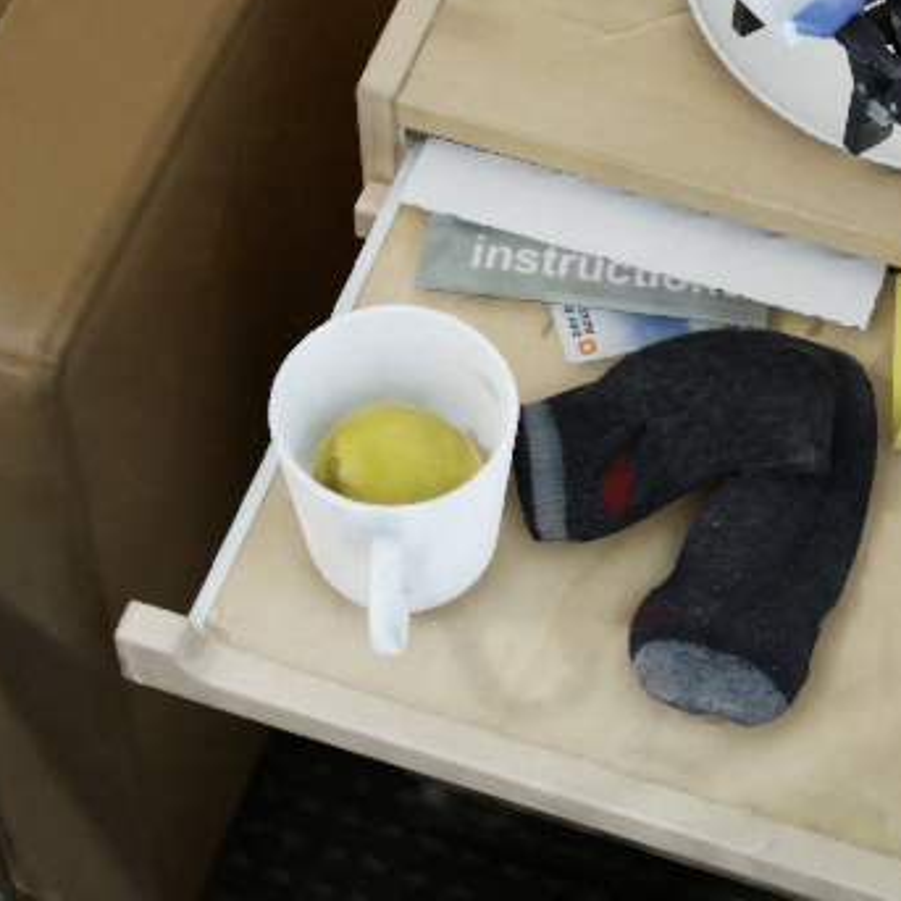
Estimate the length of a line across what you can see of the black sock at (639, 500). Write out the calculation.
Real span: about 14.5 cm
Endpoints: (515, 473), (858, 550)
Span in pixels = sqrt((858 - 515)^2 + (550 - 473)^2) = 352 px
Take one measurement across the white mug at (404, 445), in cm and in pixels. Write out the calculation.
Real span: about 12.3 cm
Endpoints: (360, 310), (455, 596)
Span in pixels = sqrt((455 - 360)^2 + (596 - 310)^2) = 301 px
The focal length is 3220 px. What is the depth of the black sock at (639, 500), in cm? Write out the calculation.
Depth = focal length * real span / span in pixels = 3220 * 14.5 / 352 = 132.6 cm
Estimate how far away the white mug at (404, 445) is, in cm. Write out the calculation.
Depth = focal length * real span / span in pixels = 3220 * 12.3 / 301 = 131.6 cm
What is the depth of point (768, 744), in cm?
128.4
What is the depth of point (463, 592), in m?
1.321
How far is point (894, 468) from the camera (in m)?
1.355
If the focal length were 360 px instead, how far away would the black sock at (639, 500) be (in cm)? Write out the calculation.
Depth = focal length * real span / span in pixels = 360 * 14.5 / 352 = 14.8 cm
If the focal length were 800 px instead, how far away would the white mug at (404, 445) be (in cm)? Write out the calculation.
Depth = focal length * real span / span in pixels = 800 * 12.3 / 301 = 32.7 cm
